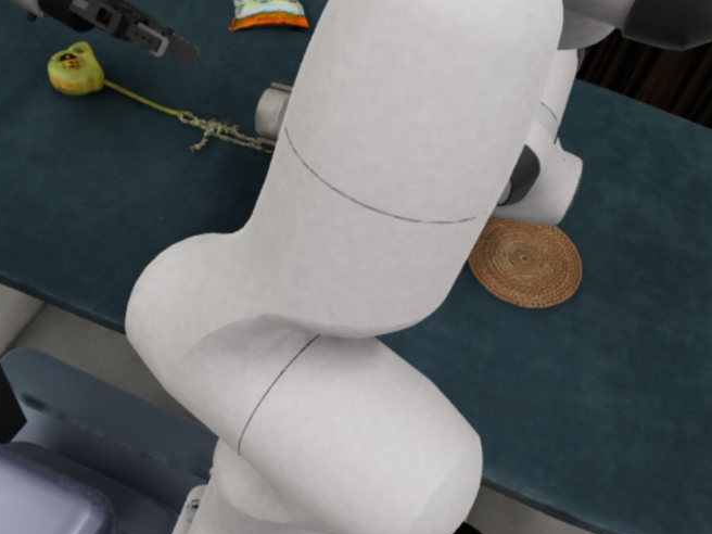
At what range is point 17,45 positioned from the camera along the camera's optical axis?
1.131m

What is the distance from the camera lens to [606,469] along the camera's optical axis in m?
0.877

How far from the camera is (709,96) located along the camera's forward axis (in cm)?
147.0

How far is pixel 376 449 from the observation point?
43.7 cm

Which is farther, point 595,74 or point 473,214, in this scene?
point 595,74

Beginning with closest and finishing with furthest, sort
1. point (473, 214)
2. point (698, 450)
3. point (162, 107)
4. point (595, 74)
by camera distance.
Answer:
point (473, 214), point (698, 450), point (162, 107), point (595, 74)

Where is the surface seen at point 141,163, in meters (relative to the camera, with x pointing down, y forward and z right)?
(-0.135, 1.038, -0.279)

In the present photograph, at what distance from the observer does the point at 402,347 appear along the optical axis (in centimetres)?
93.2

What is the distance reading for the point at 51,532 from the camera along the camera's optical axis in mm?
734

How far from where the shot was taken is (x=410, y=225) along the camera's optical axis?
1.123ft

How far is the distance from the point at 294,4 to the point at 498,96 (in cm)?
100.3

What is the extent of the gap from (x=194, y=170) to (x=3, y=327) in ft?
2.819

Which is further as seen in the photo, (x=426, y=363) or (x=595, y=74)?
(x=595, y=74)

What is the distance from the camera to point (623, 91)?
5.177 ft

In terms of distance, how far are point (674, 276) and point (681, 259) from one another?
3.3 centimetres

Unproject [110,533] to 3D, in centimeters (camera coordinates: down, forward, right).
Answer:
(25.8, 77.4, -23.8)

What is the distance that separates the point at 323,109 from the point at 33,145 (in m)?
0.814
